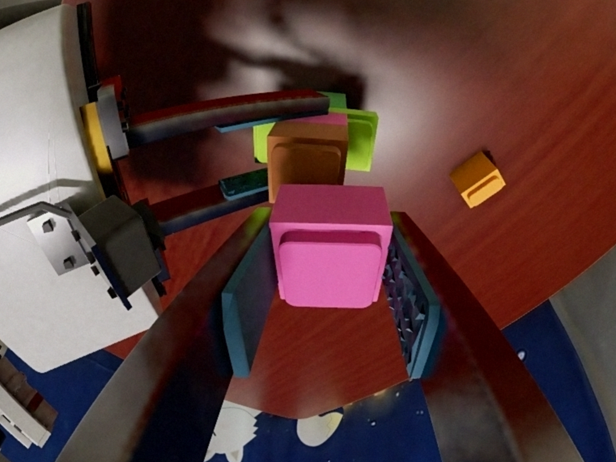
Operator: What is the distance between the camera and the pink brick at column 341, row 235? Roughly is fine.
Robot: Roughly 7 cm
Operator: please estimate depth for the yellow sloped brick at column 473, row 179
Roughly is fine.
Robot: Roughly 18 cm
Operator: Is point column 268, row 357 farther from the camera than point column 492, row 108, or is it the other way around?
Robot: Point column 268, row 357
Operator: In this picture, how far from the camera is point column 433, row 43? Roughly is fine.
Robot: Roughly 15 cm
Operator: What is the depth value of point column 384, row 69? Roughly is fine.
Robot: Roughly 16 cm
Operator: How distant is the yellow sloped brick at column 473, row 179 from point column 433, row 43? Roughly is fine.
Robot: Roughly 10 cm
